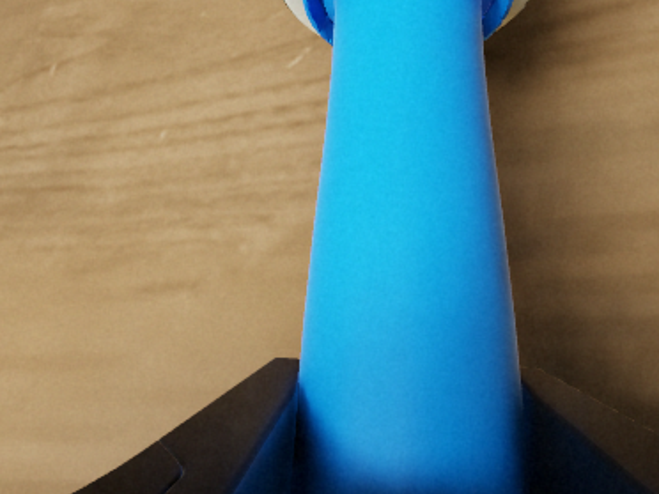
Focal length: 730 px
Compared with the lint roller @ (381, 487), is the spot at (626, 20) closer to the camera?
no
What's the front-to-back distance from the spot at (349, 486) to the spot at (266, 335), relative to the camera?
78 mm
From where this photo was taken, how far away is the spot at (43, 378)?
176 mm
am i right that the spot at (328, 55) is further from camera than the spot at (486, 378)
yes
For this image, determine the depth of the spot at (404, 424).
85 mm
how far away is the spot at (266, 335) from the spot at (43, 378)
58 mm
